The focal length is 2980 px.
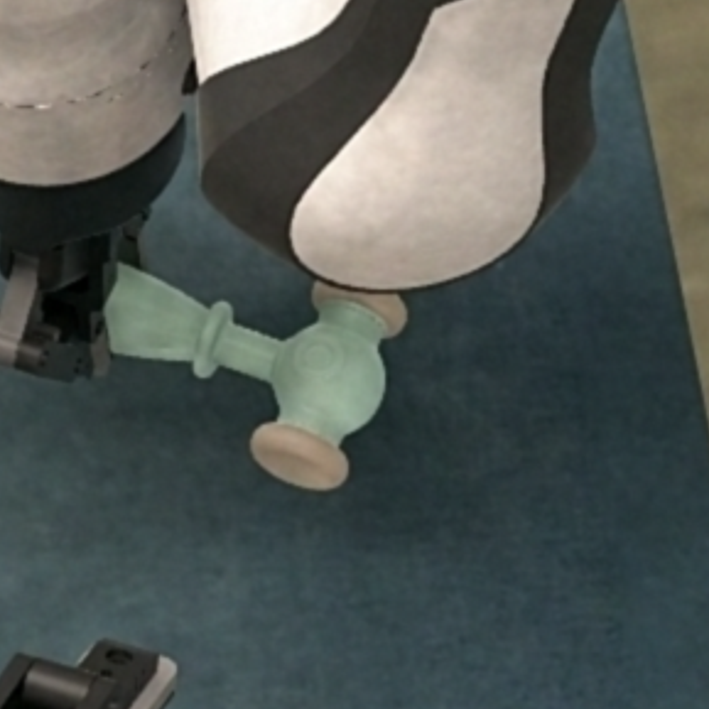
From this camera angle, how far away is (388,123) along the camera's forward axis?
27.96 inches

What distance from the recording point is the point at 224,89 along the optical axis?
2.412ft

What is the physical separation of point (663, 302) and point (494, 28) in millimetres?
417

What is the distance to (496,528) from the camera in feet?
3.459

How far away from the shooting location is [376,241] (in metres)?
0.738

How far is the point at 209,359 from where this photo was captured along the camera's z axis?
1.012m

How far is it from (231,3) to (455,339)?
0.361 m

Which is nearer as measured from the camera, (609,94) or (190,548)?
(190,548)

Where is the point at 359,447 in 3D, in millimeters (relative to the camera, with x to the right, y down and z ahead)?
(2, 33, 1068)

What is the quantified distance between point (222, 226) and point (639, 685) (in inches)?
9.13

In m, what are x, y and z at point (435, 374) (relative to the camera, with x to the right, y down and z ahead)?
(0.029, 0.007, 1.081)

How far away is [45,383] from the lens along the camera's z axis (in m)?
1.077

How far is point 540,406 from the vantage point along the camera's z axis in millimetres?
1075

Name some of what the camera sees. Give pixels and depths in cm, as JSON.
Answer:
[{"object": "light green toy hammer", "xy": [344, 359], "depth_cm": 99.7}]

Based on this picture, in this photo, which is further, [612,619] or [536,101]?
[612,619]

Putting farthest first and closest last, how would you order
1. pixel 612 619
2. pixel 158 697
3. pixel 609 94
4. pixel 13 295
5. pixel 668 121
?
pixel 668 121 → pixel 609 94 → pixel 612 619 → pixel 13 295 → pixel 158 697

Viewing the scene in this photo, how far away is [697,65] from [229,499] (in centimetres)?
99.2

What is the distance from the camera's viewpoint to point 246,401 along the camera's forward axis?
1075mm
